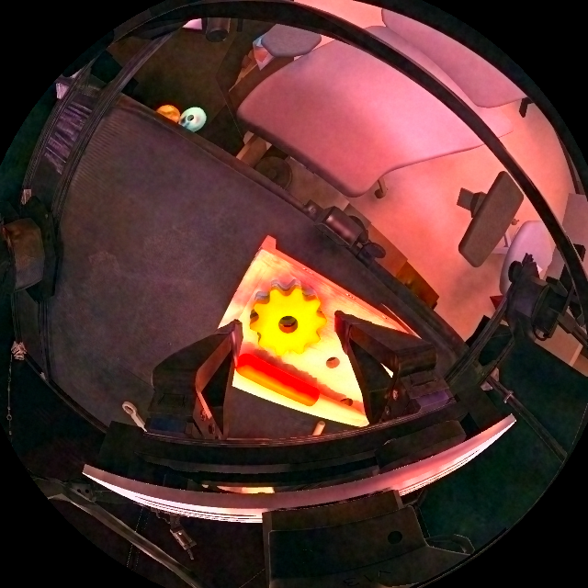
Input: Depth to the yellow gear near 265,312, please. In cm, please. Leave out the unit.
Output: 14.8
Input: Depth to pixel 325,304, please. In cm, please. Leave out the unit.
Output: 17.0
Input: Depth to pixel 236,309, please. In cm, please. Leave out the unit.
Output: 16.6
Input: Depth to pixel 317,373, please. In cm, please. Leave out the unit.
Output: 19.2
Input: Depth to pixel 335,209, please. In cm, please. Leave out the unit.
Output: 22.2
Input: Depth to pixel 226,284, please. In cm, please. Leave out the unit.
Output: 29.0
